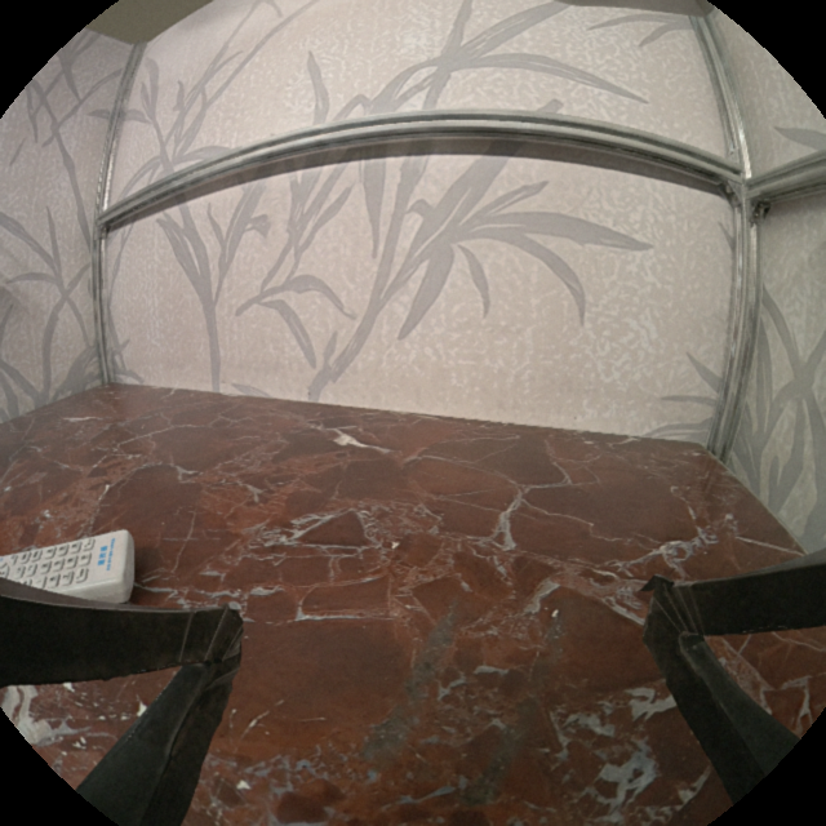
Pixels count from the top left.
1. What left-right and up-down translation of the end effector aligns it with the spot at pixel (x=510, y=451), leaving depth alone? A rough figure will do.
I'd say 9cm right and 4cm up.
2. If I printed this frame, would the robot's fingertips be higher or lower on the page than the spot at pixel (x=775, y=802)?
In the frame, the robot's fingertips appear higher than the spot at pixel (x=775, y=802).
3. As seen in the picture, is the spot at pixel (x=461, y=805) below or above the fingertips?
The spot at pixel (x=461, y=805) appears below the fingertips in the picture.
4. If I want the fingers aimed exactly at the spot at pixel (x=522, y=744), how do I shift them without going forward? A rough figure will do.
3cm right and 7cm down, then it's aligned.
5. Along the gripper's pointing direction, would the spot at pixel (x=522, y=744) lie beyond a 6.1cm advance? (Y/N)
N
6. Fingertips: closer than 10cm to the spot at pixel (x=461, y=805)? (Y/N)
Y
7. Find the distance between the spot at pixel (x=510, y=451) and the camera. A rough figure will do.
Somewhere near 33cm.
